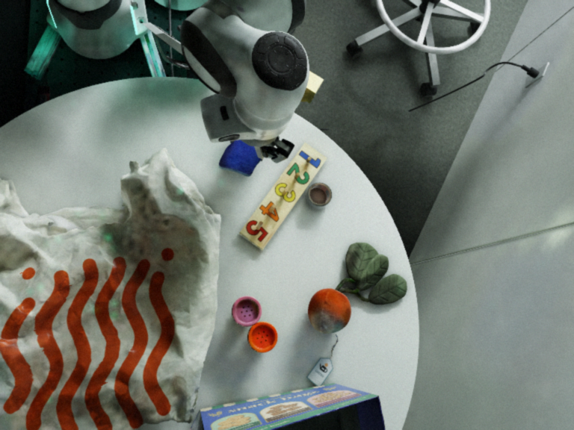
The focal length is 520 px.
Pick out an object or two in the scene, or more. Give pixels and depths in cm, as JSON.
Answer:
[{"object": "stool", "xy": [425, 8], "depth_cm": 216.0}, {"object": "tape roll", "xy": [327, 191], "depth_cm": 98.5}, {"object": "wooden number peg board", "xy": [282, 204], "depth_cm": 97.1}]

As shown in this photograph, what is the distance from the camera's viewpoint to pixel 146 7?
108.0cm

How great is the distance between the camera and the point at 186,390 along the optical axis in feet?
2.68

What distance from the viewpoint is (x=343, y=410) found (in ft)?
2.93

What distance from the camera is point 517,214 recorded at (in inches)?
56.85

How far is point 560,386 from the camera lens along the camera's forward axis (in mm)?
945

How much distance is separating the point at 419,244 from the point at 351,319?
3.950 feet

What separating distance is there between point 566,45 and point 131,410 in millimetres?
1737

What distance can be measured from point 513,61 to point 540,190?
1031 millimetres

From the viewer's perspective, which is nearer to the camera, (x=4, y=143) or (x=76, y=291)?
(x=76, y=291)

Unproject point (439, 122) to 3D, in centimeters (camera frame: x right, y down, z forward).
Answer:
(66.2, -40.2, 227.6)

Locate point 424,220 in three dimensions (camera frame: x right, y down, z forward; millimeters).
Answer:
(574, 23, 2178)

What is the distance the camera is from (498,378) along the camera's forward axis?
1.13 metres

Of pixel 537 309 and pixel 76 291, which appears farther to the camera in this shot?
pixel 537 309

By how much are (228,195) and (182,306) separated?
0.762 feet

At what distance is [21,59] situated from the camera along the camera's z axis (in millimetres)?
1029

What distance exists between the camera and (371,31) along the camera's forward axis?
2.18 metres

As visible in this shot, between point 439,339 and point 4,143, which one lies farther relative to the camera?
point 439,339
